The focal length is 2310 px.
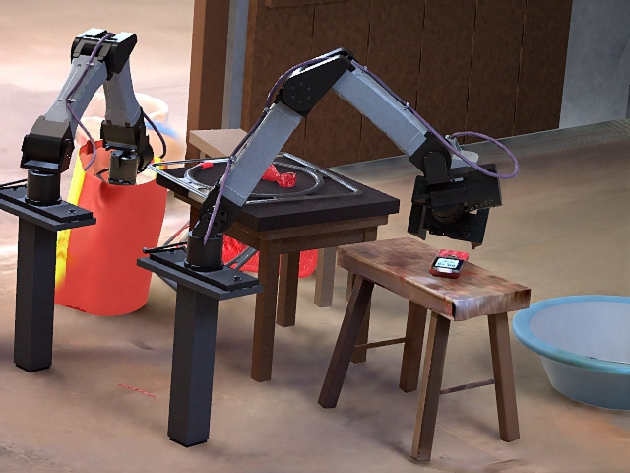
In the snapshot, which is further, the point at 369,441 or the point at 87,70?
the point at 87,70

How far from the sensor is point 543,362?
174.23 inches

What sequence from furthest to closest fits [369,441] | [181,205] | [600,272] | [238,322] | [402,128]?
[181,205] > [600,272] > [238,322] > [369,441] > [402,128]

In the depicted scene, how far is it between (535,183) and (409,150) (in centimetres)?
211.0

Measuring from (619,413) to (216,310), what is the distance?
84.3 centimetres

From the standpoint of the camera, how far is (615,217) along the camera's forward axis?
5687 mm

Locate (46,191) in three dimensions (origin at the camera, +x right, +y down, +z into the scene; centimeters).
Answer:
(-49.8, -8.3, 428.4)

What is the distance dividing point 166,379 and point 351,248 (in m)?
0.459

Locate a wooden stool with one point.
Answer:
[452, 301]

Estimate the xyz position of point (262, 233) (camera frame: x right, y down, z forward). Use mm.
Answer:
(-98, -6, 4287)

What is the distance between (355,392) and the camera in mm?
4381

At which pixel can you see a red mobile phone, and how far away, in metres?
(449,267), 4.094 metres

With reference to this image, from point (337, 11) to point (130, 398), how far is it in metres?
1.797

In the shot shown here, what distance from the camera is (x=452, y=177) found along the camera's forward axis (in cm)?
389.4

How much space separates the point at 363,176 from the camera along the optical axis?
5932 mm

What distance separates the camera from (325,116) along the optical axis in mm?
5873

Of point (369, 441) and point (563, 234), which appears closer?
point (369, 441)

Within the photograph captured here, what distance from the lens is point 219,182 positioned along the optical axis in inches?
156.24

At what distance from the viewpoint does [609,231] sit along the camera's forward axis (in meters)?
5.561
